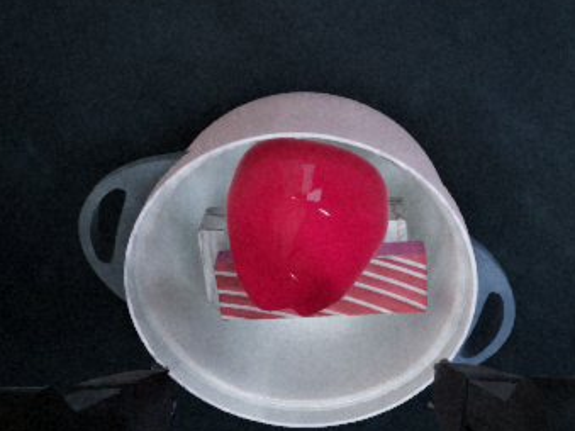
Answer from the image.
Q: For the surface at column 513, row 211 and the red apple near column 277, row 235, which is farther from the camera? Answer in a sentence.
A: Out of the surface at column 513, row 211 and the red apple near column 277, row 235, the one further from the camera is the surface at column 513, row 211.
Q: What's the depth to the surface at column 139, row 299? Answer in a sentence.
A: The surface at column 139, row 299 lies at roughly 10.7 inches from the camera.
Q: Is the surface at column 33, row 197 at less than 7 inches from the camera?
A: No
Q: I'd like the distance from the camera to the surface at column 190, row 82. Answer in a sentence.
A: Relative to the camera, the surface at column 190, row 82 sits at a depth of 11.2 inches.
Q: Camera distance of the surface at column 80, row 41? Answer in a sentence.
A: Relative to the camera, the surface at column 80, row 41 sits at a depth of 11.0 inches.
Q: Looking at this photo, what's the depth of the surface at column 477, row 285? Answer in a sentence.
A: The distance from the camera to the surface at column 477, row 285 comes out to 9.9 inches.
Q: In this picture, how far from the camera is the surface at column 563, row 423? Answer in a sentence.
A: Relative to the camera, the surface at column 563, row 423 sits at a depth of 4.6 inches.
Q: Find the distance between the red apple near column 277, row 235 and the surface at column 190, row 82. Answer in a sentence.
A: The surface at column 190, row 82 lies at a distance from the red apple near column 277, row 235 of about 3.2 inches.
